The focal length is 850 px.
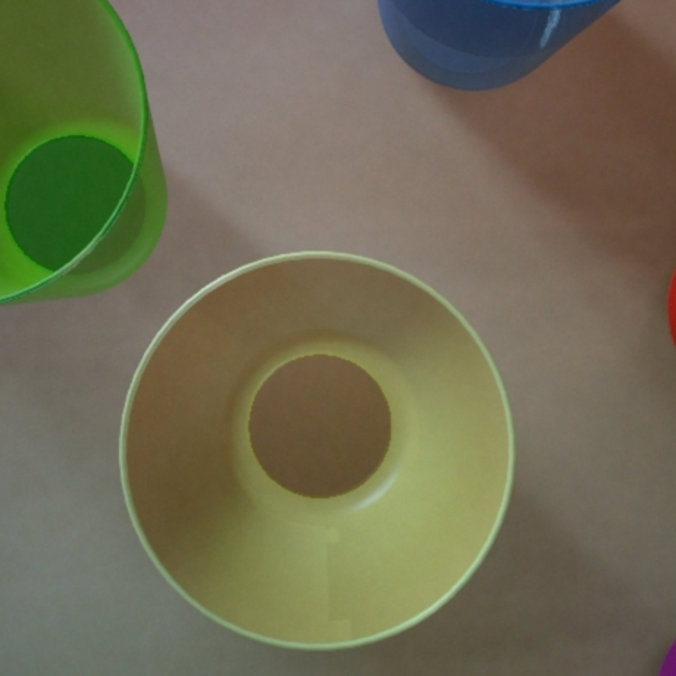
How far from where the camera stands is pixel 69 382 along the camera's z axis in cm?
24.9

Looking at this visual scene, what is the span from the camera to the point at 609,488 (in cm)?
25.0

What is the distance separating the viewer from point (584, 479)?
0.822 feet

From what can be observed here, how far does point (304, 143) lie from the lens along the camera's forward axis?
0.25 metres

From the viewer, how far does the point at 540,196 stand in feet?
0.83

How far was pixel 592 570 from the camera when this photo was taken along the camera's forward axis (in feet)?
0.82

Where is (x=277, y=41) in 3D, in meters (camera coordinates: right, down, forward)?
(-0.018, -0.090, 0.256)

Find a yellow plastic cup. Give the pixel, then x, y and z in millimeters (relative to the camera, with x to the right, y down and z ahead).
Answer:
[285,469], at (-15, 38, 248)

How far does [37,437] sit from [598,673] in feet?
0.58

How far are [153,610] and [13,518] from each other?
1.92 inches

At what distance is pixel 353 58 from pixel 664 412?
14.1cm

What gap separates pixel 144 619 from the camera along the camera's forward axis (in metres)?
0.25

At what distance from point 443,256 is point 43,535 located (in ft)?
0.47

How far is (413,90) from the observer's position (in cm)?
25.6

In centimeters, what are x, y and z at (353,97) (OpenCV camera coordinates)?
(0.5, -7.3, 25.5)
